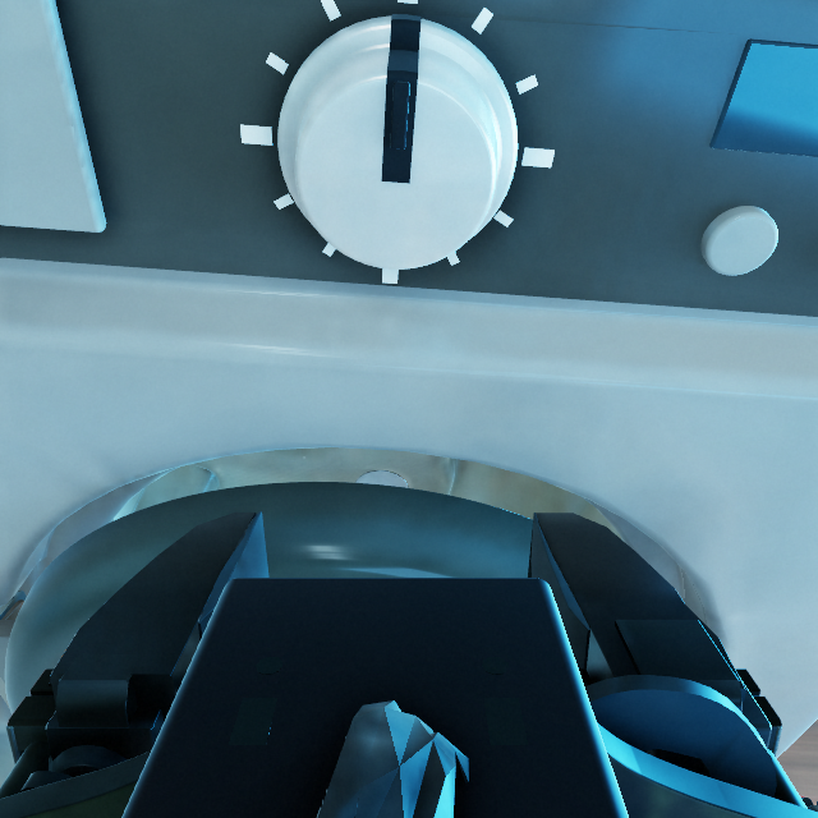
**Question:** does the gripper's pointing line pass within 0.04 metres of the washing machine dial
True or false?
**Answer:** False.

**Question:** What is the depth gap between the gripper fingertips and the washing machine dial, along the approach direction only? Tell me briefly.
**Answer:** Approx. 0.019 metres.

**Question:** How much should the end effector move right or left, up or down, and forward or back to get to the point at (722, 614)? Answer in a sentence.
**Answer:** It's 0.109 metres right, 0.071 metres down and 0.083 metres forward.

